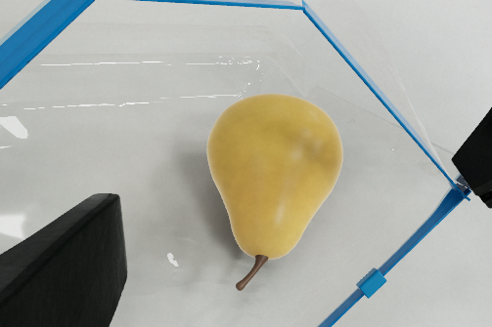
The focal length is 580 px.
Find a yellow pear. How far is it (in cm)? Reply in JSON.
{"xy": [293, 138], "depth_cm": 29.2}
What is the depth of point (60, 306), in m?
0.102
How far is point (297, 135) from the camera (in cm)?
29.2
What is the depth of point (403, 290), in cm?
32.3
